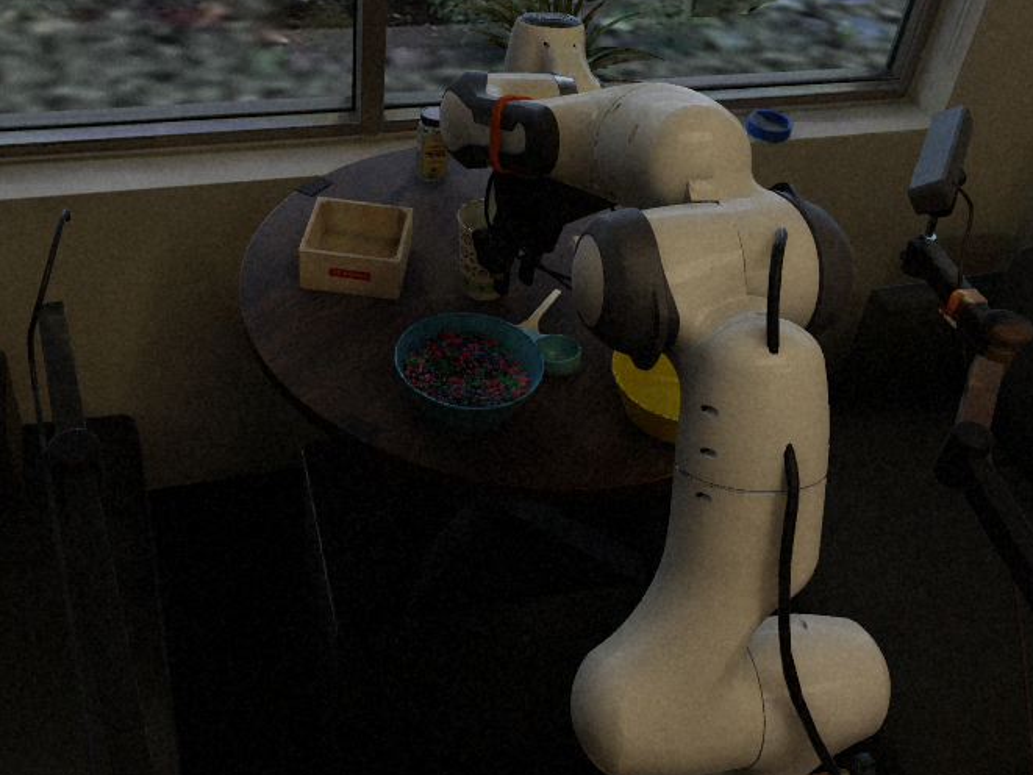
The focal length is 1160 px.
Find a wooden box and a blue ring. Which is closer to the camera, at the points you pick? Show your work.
Wooden box: at (374, 261), depth ≈ 148.0 cm
Blue ring: at (749, 127), depth ≈ 239.7 cm
Compare the depths: 148.0 < 239.7
Closer: wooden box
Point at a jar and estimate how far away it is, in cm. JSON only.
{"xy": [430, 149], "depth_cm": 171.6}
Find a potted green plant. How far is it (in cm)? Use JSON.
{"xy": [607, 60], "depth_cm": 211.8}
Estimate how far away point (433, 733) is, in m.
1.904
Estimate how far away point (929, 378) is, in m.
2.602
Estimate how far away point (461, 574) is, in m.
1.720
